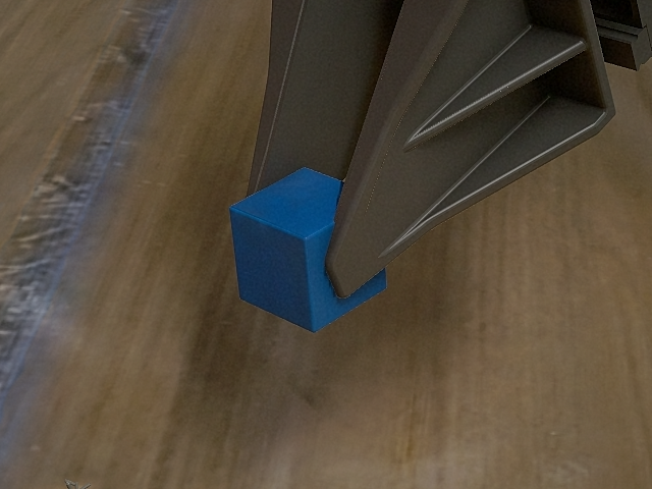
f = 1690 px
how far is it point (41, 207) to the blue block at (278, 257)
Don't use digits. one hundred ninety-eight millimetres
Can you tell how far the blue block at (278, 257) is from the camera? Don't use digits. three hundred eighty-two millimetres
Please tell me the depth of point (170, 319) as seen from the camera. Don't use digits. five hundred five millimetres
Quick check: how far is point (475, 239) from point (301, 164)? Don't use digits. one hundred fifty-five millimetres
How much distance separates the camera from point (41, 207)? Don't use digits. five hundred sixty-one millimetres
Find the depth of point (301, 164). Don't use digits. four hundred two millimetres
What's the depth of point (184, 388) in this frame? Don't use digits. four hundred seventy-five millimetres
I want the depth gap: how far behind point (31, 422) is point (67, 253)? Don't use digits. seventy-six millimetres
